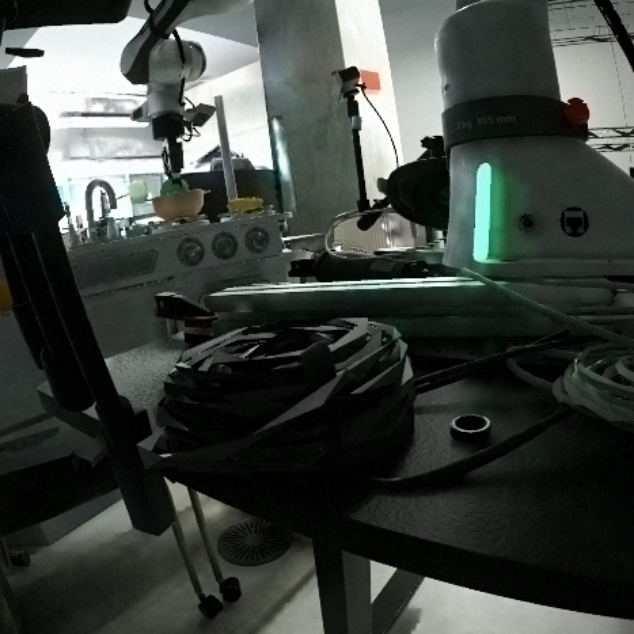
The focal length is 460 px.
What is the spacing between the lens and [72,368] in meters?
0.22

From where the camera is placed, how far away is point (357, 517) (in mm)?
165

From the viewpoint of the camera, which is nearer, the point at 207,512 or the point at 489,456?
the point at 489,456

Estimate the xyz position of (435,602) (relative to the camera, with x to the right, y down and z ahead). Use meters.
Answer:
(0.277, 0.662, 0.895)

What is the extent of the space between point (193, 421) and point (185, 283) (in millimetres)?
720

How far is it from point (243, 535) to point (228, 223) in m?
0.90

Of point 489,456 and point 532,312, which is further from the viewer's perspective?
point 532,312

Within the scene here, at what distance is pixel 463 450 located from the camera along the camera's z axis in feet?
0.67

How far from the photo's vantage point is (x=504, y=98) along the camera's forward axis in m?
0.31

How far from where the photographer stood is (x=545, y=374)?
0.26 meters

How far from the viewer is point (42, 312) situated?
8.01 inches

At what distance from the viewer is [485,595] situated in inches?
34.74

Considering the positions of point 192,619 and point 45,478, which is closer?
point 45,478

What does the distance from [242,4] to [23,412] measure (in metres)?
0.78

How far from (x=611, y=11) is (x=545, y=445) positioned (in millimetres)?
349

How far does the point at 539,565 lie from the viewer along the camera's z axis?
123mm

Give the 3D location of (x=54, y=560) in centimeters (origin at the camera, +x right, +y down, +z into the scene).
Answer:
(-80.4, 74.7, 110.3)
